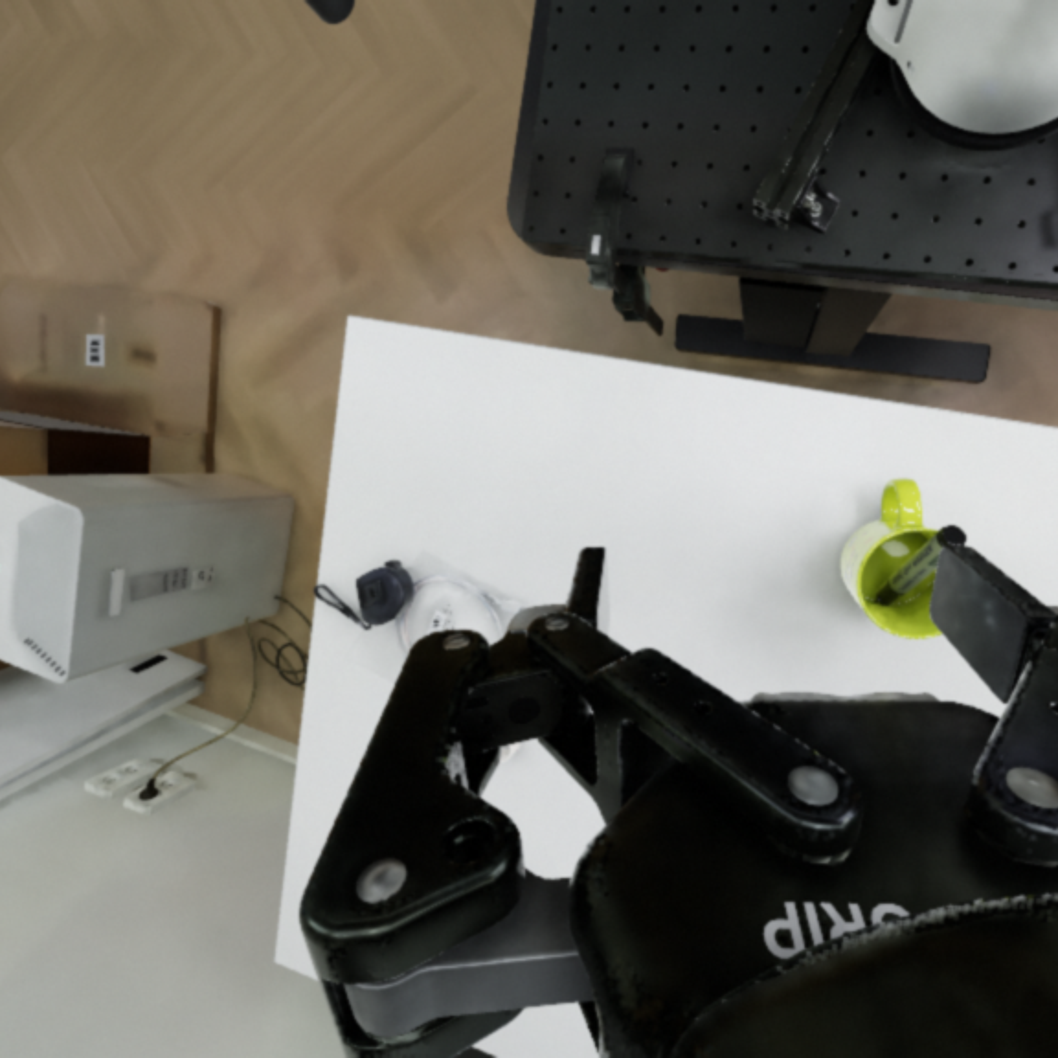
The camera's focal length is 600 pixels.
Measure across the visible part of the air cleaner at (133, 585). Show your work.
Real size ~ 38.6 cm
Endpoints: (133, 473), (133, 659)
Size in the image = 659 - 473 = 186 px
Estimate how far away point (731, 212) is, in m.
0.494
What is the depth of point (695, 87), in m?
0.492
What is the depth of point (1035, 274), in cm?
44.8
